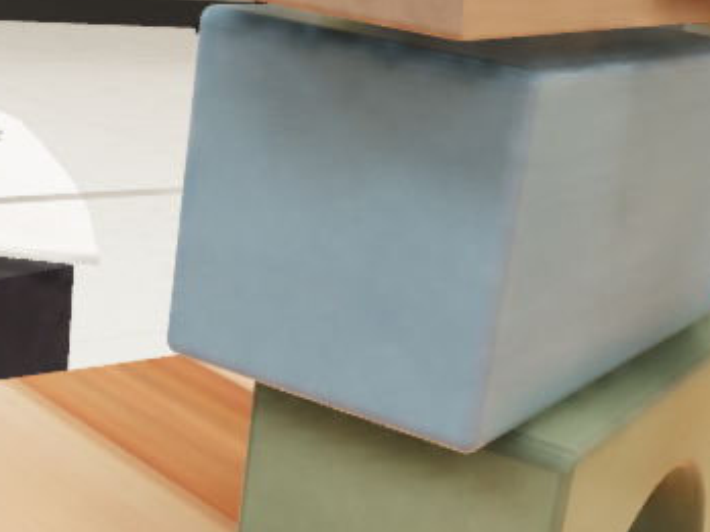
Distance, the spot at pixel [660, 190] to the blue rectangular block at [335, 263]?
3.5 cm
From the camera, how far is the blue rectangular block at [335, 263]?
11.2 cm
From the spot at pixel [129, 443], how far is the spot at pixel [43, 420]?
1.2 cm
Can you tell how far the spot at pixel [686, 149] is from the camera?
13.5 cm
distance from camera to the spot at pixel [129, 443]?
17.9 cm
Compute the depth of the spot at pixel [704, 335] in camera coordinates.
15.1 cm
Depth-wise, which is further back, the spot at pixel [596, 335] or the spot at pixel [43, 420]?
the spot at pixel [43, 420]
